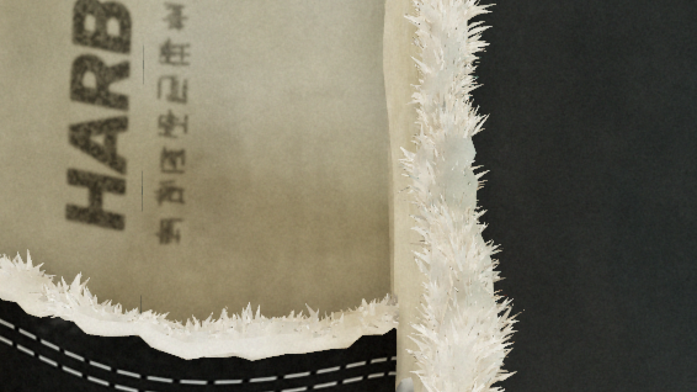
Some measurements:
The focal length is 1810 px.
> how far away is the surface at 180,308 from the surface at 572,286
65mm
> Need depth of the surface at 180,308 from the camera.
248mm
> The surface at 420,266 from the surface at 418,38, distance?
41mm
> How far is the surface at 467,197 to the surface at 617,221?
98mm
> What's the z-distance of the surface at 617,221 from the camera?
280mm
> Verify: the surface at 467,197 has smaller depth from the camera than the surface at 572,286. Reply YES or NO.
YES
> How far away does the surface at 451,260 sit from the point where this was shot?
178mm
